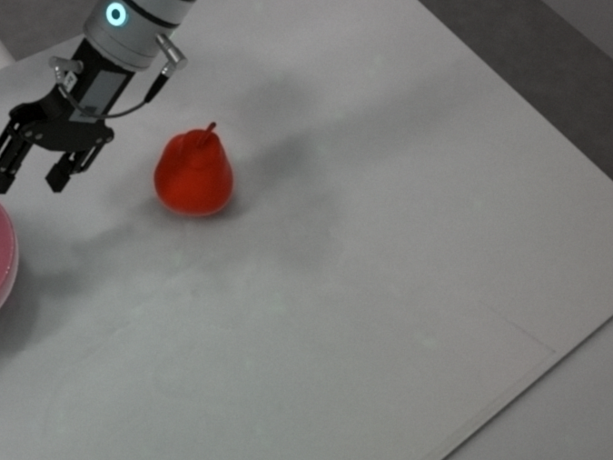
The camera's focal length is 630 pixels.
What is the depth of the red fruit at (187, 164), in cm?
61.5
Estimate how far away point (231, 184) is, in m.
0.627
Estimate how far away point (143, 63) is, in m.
0.458
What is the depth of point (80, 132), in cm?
50.3
